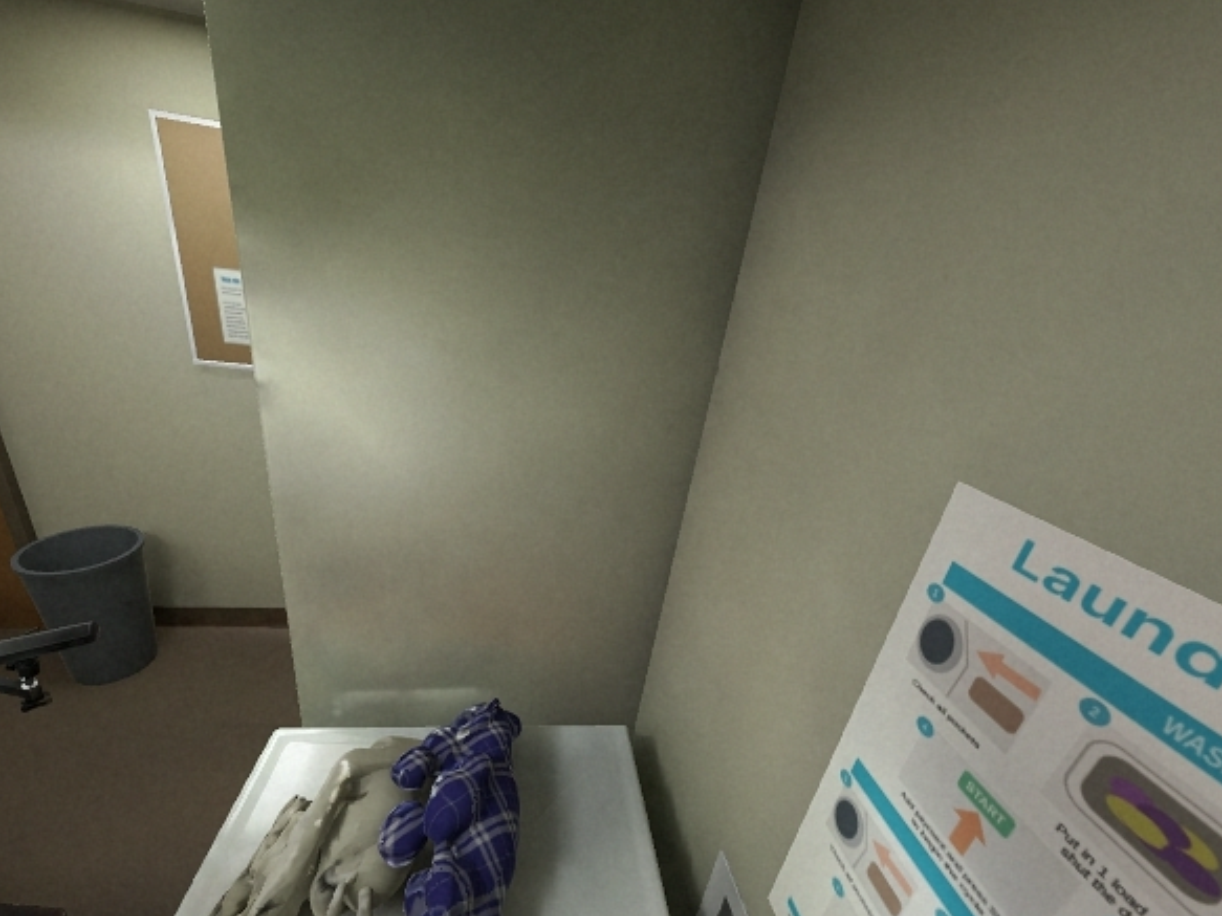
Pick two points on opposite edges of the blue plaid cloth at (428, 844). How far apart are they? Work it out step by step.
Physical size: about 18.5 cm
Edges: (377, 844), (517, 846)
Size in pixels = sqrt((517 - 377)^2 + (846 - 844)^2) = 140 px
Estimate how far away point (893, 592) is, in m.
0.478
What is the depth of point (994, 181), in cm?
40.1
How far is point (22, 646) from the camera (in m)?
0.820
